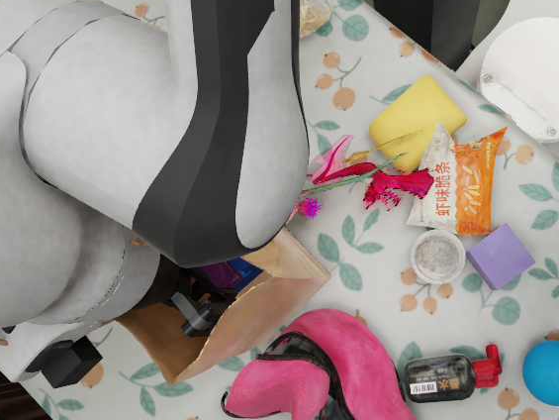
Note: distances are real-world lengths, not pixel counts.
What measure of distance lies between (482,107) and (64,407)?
1.923ft

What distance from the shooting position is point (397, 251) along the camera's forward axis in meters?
0.692

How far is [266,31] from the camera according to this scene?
247 millimetres

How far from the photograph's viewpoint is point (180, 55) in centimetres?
24.3

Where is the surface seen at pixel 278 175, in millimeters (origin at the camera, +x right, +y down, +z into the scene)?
(0, -16, 284)

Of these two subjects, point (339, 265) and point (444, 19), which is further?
point (444, 19)

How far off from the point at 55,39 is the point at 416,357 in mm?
512

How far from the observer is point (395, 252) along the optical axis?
69.2cm

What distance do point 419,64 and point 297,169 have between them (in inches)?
18.46

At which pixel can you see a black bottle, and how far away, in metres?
(430, 375), 0.638 metres

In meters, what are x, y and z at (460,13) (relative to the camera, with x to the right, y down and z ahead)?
(0.321, -0.350, 1.057)

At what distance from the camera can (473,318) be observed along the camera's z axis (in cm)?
66.4

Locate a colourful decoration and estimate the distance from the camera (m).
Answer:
[380,179], 0.652 m

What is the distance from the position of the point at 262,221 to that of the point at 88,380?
1.766ft

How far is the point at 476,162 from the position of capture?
0.645 m

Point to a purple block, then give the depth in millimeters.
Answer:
(507, 258), 616 millimeters

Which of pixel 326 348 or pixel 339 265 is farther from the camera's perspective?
pixel 339 265

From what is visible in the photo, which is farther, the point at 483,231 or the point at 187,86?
the point at 483,231

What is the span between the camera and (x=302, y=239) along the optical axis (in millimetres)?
718

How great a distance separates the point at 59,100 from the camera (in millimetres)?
287
